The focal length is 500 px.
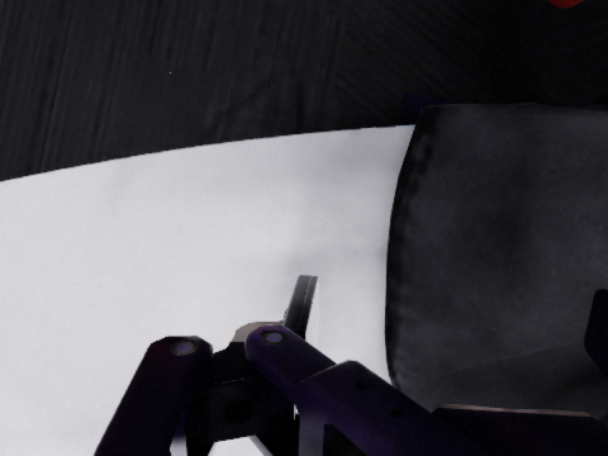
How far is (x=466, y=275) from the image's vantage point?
199 millimetres

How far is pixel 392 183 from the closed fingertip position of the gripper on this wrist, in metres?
0.055

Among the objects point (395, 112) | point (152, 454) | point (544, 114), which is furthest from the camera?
point (395, 112)

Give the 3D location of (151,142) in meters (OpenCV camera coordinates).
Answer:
(-0.286, -0.161, 0.974)

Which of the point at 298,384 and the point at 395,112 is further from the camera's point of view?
the point at 395,112

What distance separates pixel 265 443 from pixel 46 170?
1.009 meters

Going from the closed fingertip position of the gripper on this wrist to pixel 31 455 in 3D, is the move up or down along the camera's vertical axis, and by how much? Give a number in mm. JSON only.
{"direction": "down", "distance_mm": 72}

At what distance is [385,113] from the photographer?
937mm

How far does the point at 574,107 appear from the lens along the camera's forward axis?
196mm

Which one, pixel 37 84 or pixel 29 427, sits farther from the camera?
pixel 37 84

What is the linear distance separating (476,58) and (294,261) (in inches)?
33.70

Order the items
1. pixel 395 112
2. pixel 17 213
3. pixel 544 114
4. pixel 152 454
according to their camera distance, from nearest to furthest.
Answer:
pixel 152 454, pixel 544 114, pixel 17 213, pixel 395 112

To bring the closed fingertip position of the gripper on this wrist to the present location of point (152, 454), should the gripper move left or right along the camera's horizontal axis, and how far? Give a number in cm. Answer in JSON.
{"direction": "left", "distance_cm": 7.2}

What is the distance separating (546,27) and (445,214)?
0.899 metres

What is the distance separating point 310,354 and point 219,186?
118mm

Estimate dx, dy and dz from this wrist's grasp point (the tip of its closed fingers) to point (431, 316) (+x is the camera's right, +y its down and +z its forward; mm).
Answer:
(3, 14, 31)

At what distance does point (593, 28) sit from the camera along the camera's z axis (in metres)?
0.907

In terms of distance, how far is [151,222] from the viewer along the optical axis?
0.698 ft

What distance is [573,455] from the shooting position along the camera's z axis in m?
0.083

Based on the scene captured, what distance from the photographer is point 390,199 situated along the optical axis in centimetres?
20.5

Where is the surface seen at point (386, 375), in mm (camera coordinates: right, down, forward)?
(34, 60, 204)

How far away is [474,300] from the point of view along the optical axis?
19.9 centimetres

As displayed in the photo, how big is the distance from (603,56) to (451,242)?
0.926m

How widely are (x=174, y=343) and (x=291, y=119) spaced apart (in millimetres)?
871

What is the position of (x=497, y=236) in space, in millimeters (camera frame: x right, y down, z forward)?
(78, 3, 198)

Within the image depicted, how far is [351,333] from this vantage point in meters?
0.205

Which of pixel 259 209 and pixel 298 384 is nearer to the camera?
pixel 298 384
